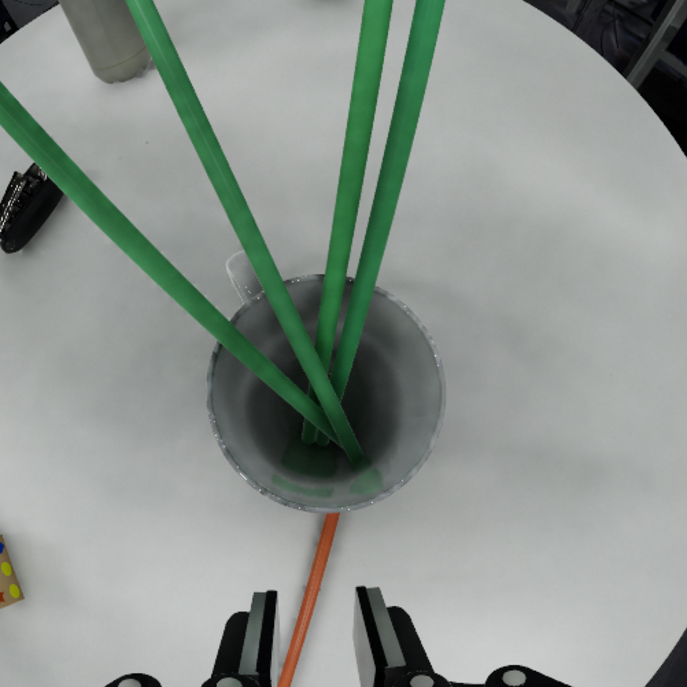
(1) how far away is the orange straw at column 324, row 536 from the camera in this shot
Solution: 211 mm.
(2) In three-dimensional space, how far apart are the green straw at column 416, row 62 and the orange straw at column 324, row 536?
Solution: 227 mm.
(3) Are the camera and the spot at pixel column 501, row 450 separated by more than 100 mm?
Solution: Yes.
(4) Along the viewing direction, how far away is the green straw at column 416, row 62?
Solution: 91 mm.
